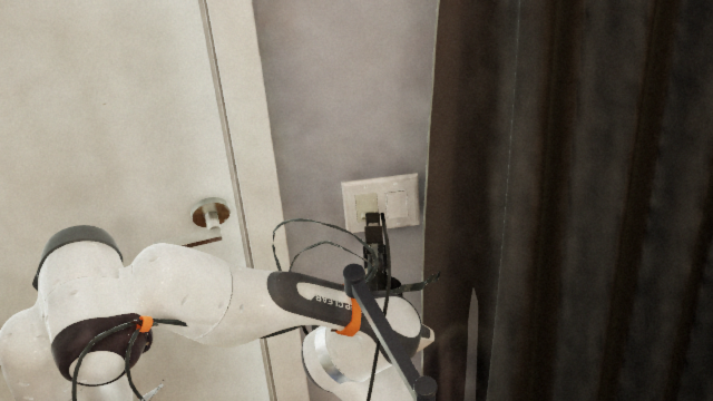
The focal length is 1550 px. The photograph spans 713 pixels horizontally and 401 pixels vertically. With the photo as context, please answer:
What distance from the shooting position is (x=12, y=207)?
2553mm

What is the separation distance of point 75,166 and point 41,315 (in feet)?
1.916

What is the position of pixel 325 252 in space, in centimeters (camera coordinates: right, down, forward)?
(-4.9, 8.3, 248.8)

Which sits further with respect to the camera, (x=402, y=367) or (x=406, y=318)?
(x=406, y=318)

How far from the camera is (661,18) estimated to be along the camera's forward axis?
6.814ft

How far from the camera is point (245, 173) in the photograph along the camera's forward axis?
2283mm

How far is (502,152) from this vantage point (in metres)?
2.309

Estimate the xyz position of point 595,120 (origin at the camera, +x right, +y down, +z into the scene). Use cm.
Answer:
(34.2, -11.4, 222.0)

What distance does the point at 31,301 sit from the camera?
2.752 meters

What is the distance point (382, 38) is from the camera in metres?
2.135

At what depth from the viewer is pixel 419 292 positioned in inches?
102.28

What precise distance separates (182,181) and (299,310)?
65.7 cm

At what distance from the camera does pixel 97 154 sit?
2505 millimetres

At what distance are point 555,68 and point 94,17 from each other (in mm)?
687

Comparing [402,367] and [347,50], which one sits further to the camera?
[347,50]

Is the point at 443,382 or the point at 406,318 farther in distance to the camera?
the point at 443,382

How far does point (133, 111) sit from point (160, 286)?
0.595 meters

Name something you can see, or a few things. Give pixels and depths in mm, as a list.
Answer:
- light switch (396, 205): 2405 mm
